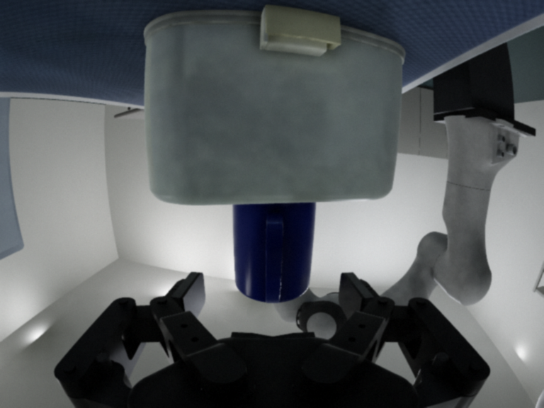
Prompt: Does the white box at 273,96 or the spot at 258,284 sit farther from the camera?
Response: spot at 258,284

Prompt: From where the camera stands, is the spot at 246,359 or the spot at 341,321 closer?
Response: spot at 246,359

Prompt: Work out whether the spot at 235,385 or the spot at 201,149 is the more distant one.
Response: spot at 201,149

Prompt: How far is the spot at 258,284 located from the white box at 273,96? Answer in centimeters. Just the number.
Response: 14.0

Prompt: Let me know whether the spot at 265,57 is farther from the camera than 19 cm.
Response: Nope.

